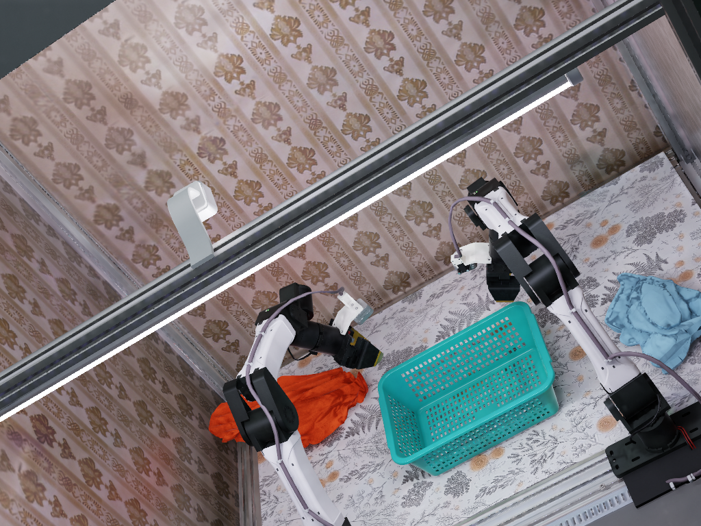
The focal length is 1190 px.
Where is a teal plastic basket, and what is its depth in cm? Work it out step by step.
Position in the image: (519, 311)
Edges: (386, 436), (548, 350)
Span in the image = √((548 - 386)² + (436 - 350)²) = 183 px
True span ≈ 35.6 cm
Distance from the camera = focal length × true span / span in the image = 1190 × 35.6 / 183 = 231.5 cm
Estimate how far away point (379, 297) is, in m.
2.812
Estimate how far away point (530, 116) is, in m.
2.573
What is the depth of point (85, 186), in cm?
255.3
